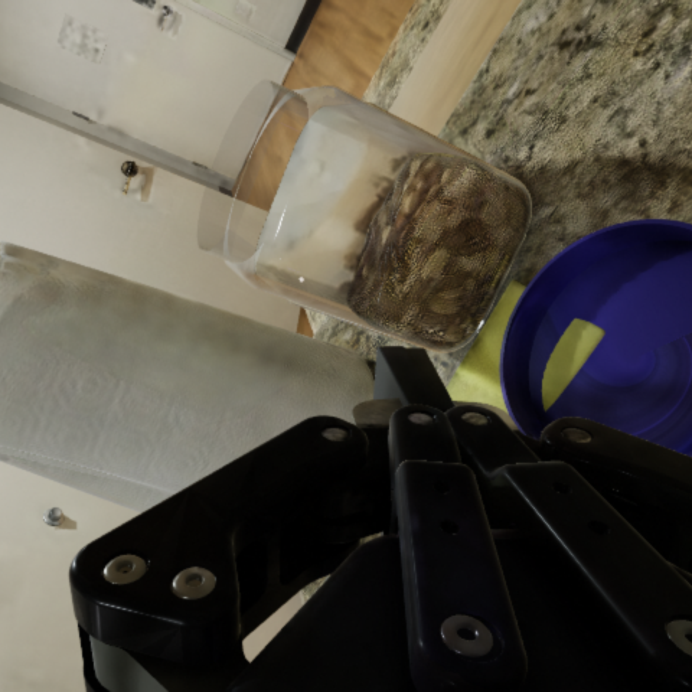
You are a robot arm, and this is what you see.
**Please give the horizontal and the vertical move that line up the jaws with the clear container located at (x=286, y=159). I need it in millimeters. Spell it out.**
Twenty-eight millimetres to the left and thirty-seven millimetres up

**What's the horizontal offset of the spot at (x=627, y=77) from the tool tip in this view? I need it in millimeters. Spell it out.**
One hundred fifty-seven millimetres to the right

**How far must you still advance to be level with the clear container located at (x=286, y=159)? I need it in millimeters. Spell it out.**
One hundred eighty-five millimetres

